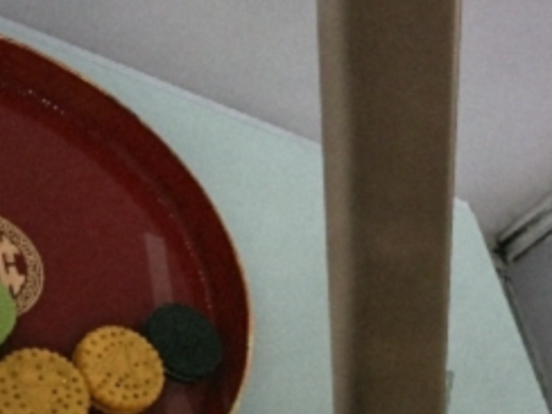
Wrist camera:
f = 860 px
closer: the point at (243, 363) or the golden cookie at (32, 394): the golden cookie at (32, 394)
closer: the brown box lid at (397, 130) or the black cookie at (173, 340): the brown box lid
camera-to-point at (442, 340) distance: 0.09 meters
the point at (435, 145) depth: 0.08 meters
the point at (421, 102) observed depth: 0.08 meters
